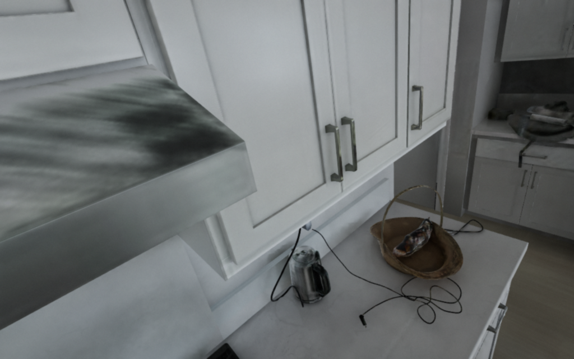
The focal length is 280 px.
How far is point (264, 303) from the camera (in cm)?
111.4
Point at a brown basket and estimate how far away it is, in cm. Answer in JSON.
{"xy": [443, 255], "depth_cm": 118.2}
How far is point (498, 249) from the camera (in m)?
1.171
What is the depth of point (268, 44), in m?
0.521
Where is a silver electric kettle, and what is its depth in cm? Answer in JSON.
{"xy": [309, 275], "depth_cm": 103.5}
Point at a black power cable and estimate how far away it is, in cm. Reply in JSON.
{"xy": [363, 322], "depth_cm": 97.9}
